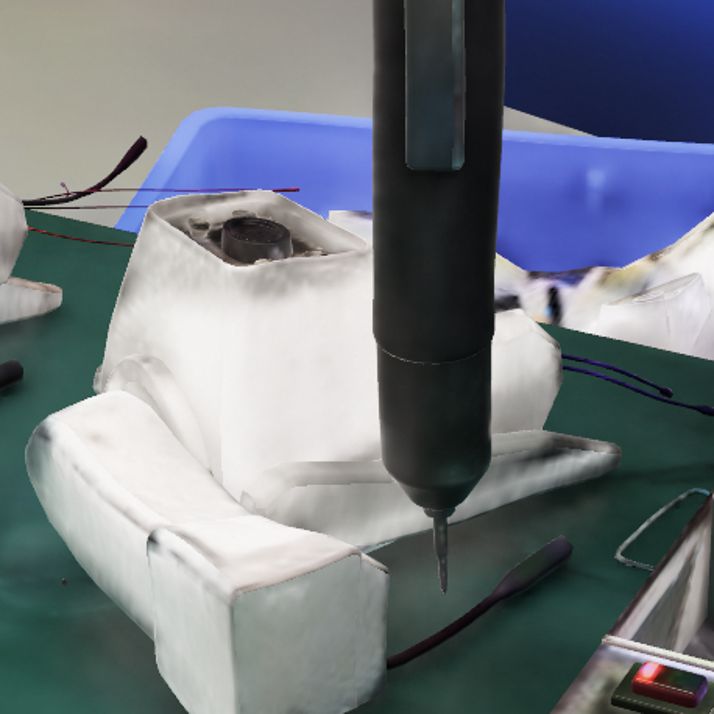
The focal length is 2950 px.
From the lens, the surface at (x=540, y=225) is about 2.4 meters away.
From the lens, the black electric screwdriver located at (x=434, y=31) is about 0.8 meters away.
From the lens, the surface at (x=139, y=432) is about 0.9 meters away.
From the lens, the surface at (x=604, y=234) is about 2.4 meters away.
From the lens, the surface at (x=346, y=594) is about 0.9 meters away.
From the lens, the surface at (x=577, y=139) is about 2.3 meters away.
Between the surface at (x=569, y=270) and the black electric screwdriver located at (x=434, y=31), the distance is 1.5 meters.
Seen from the camera, the surface at (x=569, y=270) lies at a depth of 2.3 meters.
